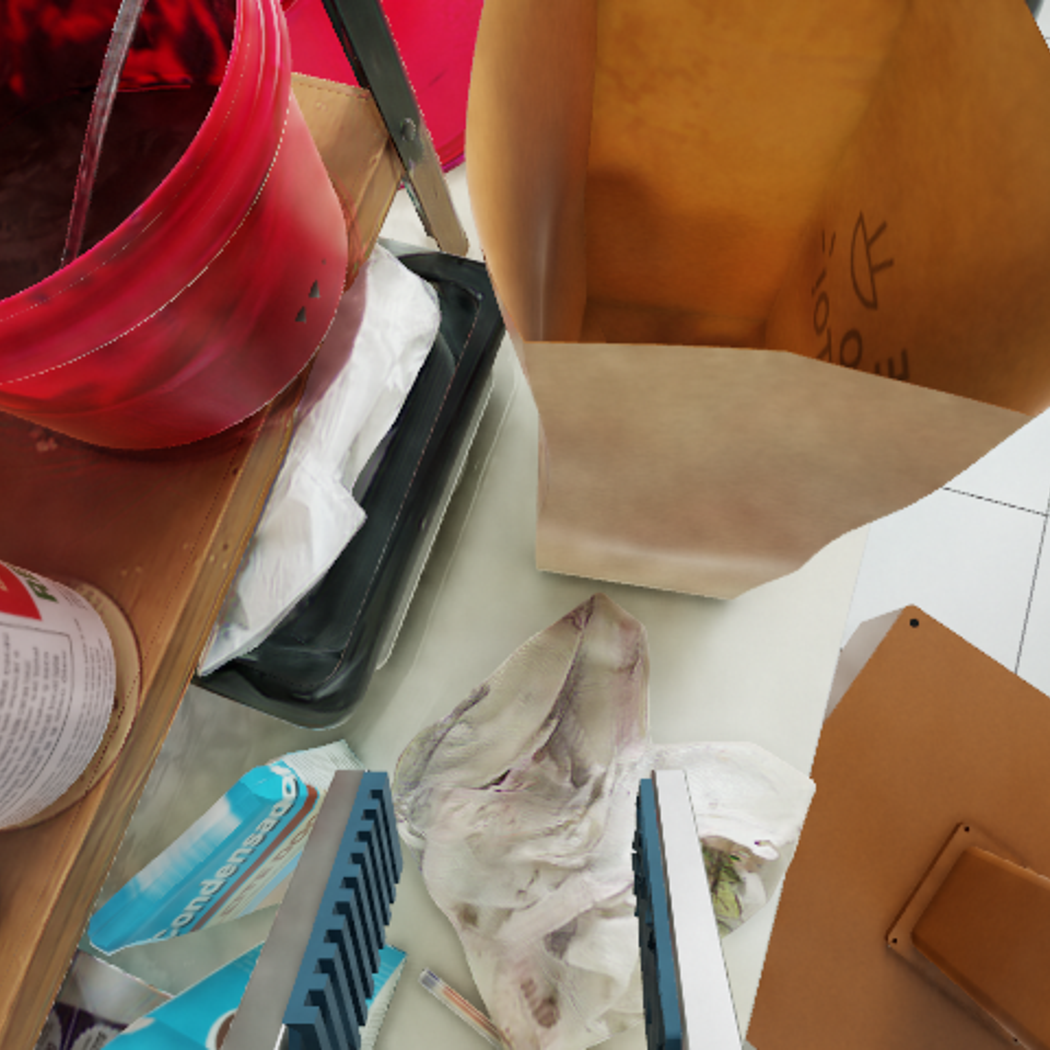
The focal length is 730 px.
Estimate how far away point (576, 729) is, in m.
0.37
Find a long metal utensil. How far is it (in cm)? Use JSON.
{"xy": [103, 101], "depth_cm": 26.3}
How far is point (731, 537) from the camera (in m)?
0.29
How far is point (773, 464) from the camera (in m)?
0.23
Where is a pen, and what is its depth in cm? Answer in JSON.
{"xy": [473, 1013], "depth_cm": 38.2}
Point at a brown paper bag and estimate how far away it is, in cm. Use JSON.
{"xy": [712, 322], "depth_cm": 46.6}
